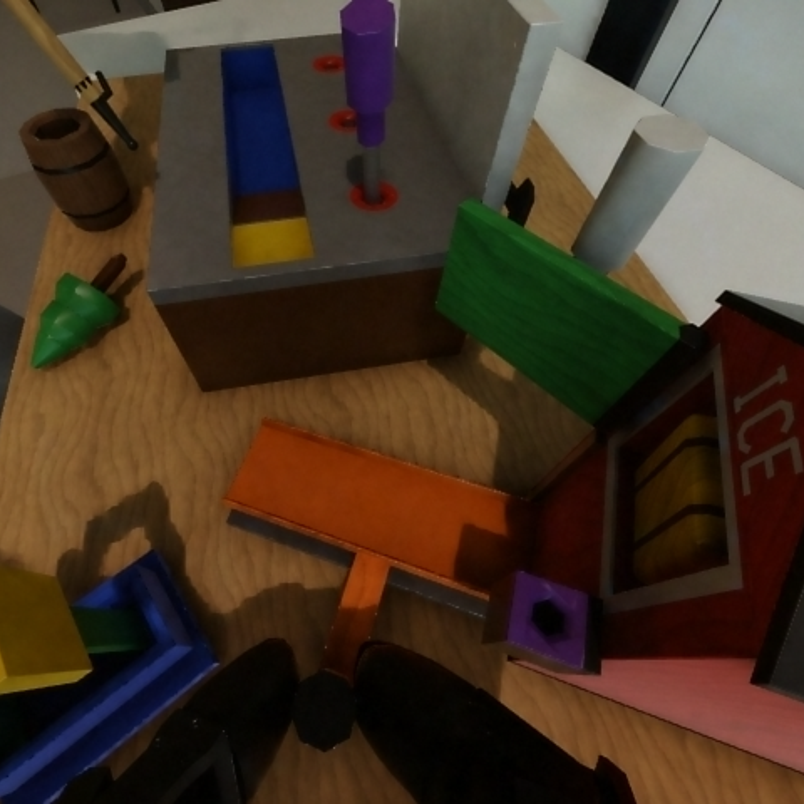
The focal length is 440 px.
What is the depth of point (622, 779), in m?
0.08
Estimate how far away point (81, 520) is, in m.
0.18
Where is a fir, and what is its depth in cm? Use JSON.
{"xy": [64, 324], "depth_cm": 20.4}
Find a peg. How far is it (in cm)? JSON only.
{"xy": [377, 56], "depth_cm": 11.6}
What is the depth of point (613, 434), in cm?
11.8
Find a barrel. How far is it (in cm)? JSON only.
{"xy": [52, 149], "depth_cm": 22.3}
